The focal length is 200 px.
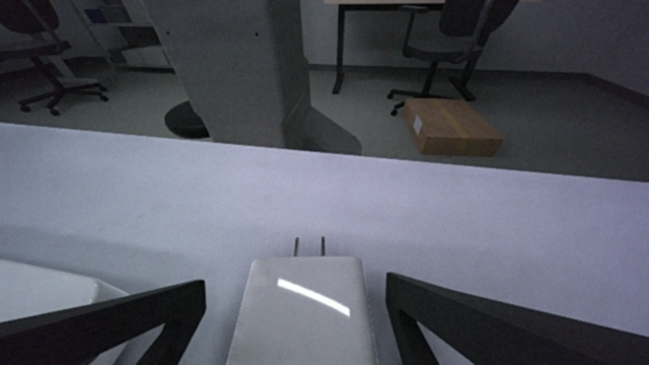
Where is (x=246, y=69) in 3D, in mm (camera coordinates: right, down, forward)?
(-118, -173, 303)

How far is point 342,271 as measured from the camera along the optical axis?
7.5cm

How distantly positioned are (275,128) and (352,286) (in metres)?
0.341

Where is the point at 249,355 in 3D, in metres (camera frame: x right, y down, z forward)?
(-0.022, 0.052, 0.059)

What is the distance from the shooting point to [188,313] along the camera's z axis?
72 mm

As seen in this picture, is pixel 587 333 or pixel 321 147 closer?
pixel 587 333

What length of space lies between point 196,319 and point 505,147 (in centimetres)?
182.0

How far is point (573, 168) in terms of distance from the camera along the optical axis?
117.8 cm

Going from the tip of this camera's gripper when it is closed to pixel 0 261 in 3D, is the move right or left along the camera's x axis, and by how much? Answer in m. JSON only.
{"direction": "left", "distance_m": 0.119}

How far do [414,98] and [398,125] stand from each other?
0.273 meters

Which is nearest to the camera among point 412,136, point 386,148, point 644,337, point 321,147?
point 644,337

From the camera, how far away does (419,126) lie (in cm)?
132.7

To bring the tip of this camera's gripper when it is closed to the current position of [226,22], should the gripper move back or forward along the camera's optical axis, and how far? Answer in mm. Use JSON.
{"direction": "forward", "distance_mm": 183}

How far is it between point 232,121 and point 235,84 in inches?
2.83

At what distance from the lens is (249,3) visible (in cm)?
24.8

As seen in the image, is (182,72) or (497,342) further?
(182,72)

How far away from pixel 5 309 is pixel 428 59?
1.738 m

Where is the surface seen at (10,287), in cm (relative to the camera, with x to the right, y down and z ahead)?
(-11.5, 3.8, 7.3)

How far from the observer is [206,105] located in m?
0.359

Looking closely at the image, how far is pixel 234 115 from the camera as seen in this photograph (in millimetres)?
362

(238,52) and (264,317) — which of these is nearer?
(264,317)

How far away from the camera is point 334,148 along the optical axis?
644 mm

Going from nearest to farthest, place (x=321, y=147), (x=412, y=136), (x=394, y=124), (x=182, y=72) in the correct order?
(x=182, y=72) → (x=321, y=147) → (x=412, y=136) → (x=394, y=124)

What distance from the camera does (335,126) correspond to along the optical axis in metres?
0.731

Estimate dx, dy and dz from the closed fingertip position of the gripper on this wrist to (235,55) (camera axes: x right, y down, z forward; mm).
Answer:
(-119, -233, 209)

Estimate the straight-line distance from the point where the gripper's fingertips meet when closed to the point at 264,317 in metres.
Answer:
0.019

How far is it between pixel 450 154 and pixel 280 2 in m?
1.330
